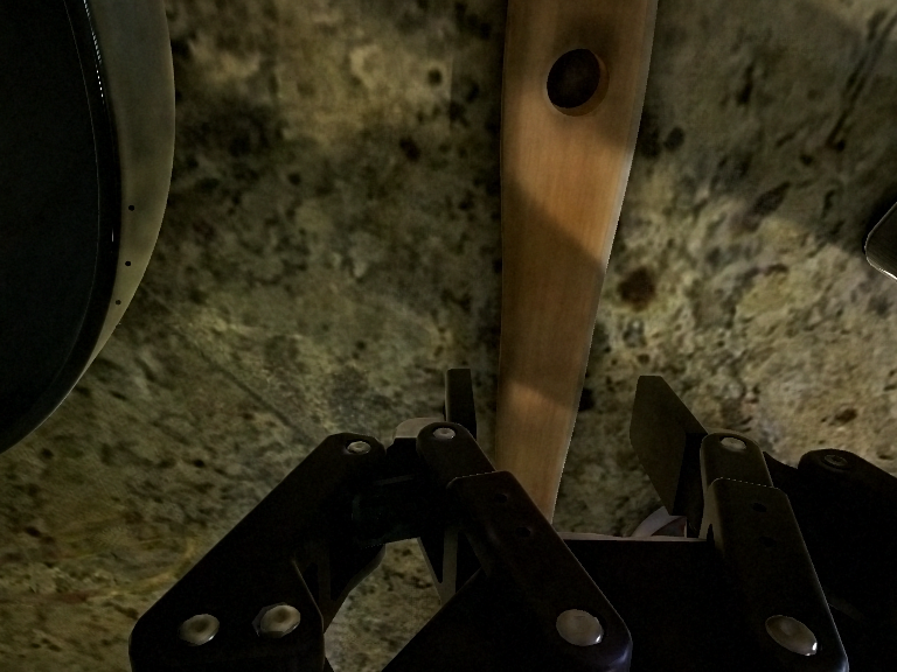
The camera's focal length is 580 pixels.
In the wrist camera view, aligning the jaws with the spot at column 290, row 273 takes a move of 7.6 centimetres to the left and 3.7 centimetres up.
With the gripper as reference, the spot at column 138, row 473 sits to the left.
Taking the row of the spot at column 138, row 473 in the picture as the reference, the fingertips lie above it.
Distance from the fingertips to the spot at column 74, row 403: 15.6 centimetres.
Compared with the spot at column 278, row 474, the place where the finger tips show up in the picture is higher.
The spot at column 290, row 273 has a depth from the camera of 16.5 centimetres.
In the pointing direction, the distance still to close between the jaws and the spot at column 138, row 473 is 2.2 centimetres.
